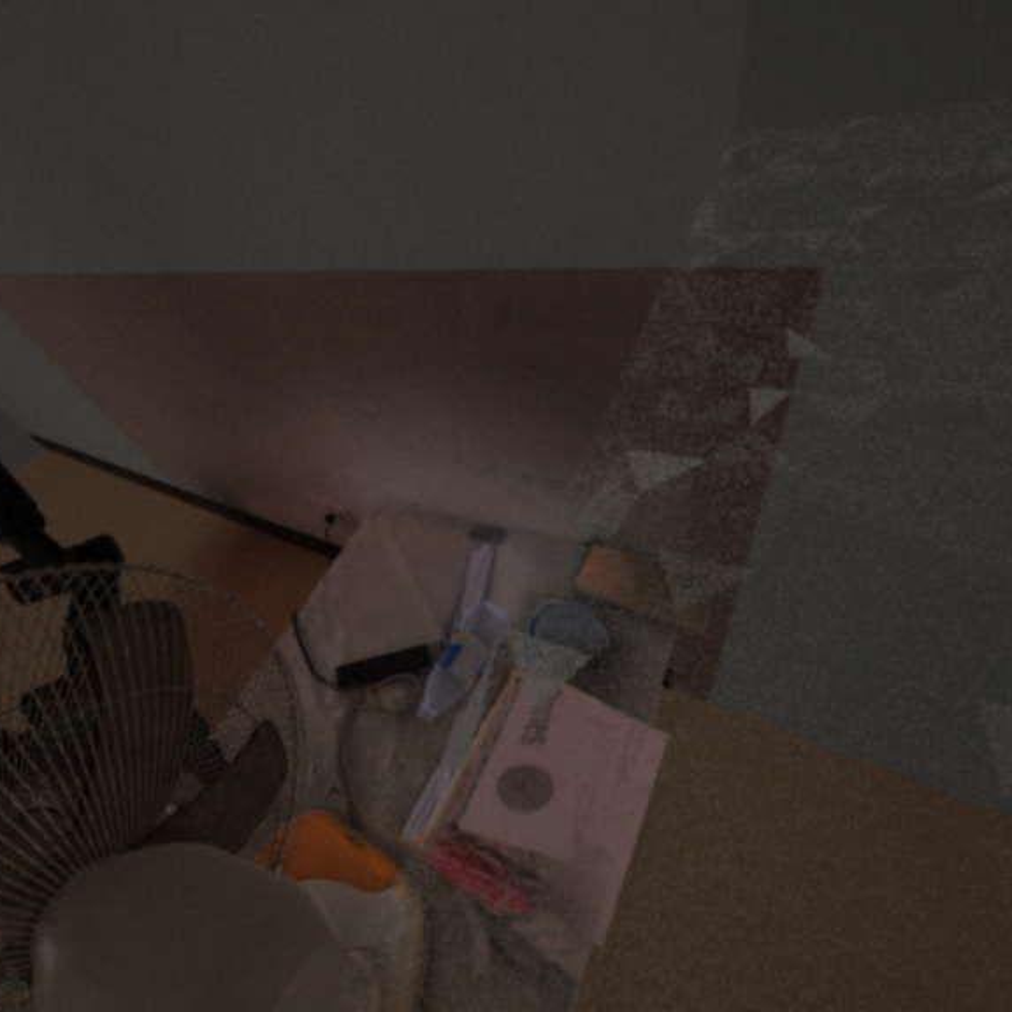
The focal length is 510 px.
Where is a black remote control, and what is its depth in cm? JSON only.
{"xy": [394, 663], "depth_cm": 82.9}
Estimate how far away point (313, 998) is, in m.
0.289
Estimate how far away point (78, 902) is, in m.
0.321
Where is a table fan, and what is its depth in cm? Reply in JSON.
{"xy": [185, 919], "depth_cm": 29.2}
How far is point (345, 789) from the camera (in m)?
0.731
